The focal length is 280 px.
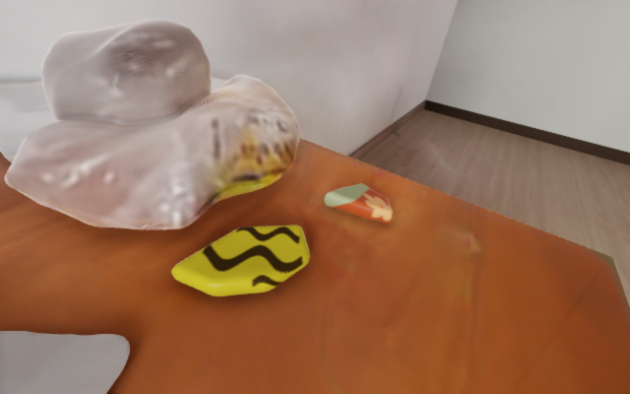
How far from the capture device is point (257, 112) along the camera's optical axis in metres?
0.203

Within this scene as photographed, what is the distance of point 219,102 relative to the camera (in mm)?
201

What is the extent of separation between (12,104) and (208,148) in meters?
0.276

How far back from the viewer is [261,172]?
20.0cm

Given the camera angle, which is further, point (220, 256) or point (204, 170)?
point (204, 170)

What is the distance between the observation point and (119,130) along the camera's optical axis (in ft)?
0.613

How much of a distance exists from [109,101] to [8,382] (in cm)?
15.3

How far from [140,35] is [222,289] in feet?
0.539

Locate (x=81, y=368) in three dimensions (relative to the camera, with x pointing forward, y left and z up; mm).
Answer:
(111, 92, -67)

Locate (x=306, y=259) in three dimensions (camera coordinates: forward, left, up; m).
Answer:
(0.163, 0.005, -0.036)

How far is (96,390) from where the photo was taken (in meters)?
0.107

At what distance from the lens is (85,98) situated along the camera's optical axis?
182mm

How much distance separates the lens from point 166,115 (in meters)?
0.197

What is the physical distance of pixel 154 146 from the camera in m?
0.179

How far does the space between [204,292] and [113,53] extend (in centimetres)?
15.2

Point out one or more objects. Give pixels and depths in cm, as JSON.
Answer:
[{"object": "yellow faceted block", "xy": [205, 272], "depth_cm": 14.3}, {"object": "crumpled plastic bag", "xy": [152, 171], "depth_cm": 17.1}]

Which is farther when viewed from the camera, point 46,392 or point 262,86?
point 262,86
